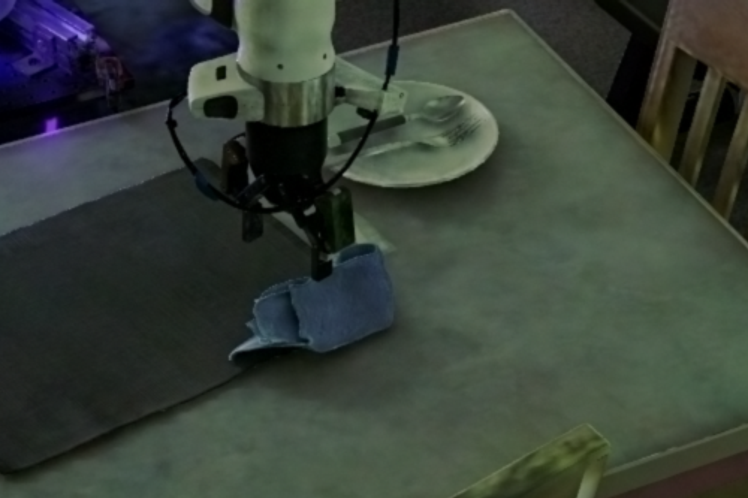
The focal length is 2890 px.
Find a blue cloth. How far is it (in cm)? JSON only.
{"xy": [331, 316], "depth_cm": 275.6}
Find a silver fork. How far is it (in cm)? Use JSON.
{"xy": [434, 142], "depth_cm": 303.1}
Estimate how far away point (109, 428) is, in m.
2.669
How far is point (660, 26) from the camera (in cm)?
388.5
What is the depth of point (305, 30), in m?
2.528
